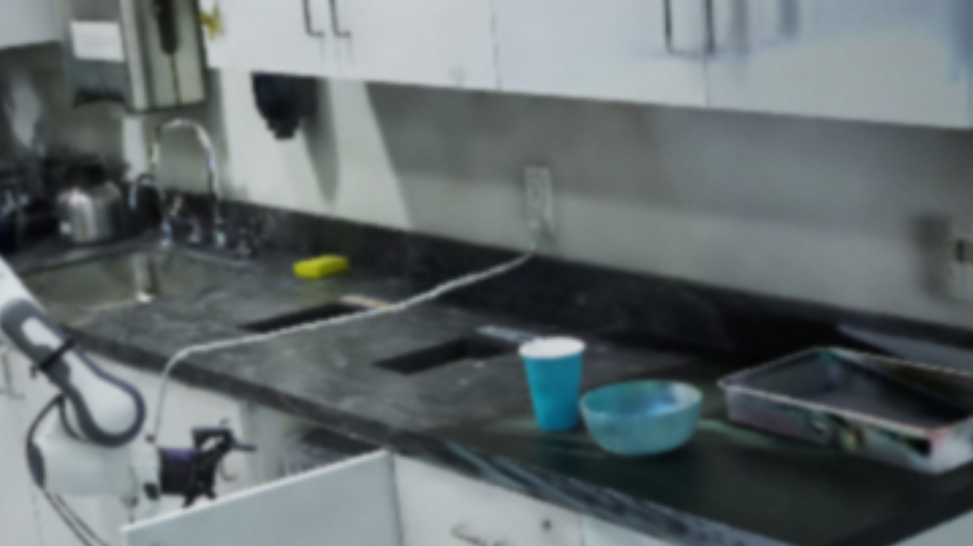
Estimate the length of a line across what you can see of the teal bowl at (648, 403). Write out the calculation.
True size ≈ 15.6 cm
Edges: (585, 416), (698, 416)
Apparent size = 698 - 585 = 113 px
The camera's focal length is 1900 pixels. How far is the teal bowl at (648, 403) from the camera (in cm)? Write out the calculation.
Distance from the camera = focal length · true size / apparent size = 1900 · 15.6 / 113 = 262.3 cm
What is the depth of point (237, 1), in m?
3.408
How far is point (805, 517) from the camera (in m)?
2.358
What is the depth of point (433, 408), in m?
2.924
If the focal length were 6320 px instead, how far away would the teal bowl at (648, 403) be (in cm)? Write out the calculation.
Distance from the camera = focal length · true size / apparent size = 6320 · 15.6 / 113 = 872.5 cm
